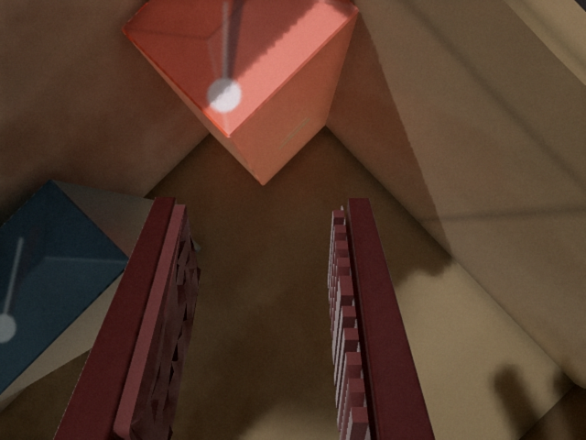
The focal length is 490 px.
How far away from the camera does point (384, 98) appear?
0.668ft

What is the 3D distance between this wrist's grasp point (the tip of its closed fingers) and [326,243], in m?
0.24

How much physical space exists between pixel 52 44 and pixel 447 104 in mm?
122

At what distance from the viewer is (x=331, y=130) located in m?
0.33

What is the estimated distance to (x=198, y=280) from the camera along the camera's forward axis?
0.329 feet

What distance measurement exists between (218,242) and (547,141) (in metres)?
0.24

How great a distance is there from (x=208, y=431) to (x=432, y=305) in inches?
6.84

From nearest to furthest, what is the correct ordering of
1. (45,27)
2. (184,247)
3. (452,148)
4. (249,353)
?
(184,247) → (45,27) → (452,148) → (249,353)

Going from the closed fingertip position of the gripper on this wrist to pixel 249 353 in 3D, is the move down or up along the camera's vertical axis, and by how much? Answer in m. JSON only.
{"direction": "down", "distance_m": 0.086}

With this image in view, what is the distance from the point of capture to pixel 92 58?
162 millimetres

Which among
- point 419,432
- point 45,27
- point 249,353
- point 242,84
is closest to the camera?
point 419,432

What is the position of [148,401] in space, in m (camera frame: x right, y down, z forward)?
(-0.019, 0.024, 0.066)

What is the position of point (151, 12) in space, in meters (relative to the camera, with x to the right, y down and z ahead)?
(-0.046, -0.067, 0.159)

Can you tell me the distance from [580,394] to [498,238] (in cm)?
17.1

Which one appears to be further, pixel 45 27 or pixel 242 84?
pixel 242 84

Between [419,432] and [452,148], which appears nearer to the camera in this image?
[419,432]

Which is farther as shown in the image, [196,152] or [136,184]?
[196,152]

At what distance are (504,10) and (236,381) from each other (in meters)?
0.29

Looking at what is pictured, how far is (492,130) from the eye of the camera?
0.15 metres

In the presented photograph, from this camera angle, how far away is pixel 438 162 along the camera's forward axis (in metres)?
0.21

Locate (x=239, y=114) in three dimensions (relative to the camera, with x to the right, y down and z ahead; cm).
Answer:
(-1.7, -3.4, 15.8)

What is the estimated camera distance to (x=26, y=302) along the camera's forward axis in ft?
0.63

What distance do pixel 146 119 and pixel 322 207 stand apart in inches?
5.53

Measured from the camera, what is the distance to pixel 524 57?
112 millimetres

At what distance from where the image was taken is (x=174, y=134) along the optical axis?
282 millimetres

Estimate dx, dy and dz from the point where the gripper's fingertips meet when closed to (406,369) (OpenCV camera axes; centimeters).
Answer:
(2.1, 1.5, -3.4)

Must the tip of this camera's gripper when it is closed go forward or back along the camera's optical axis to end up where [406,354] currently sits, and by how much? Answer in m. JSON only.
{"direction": "back", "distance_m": 0.032}
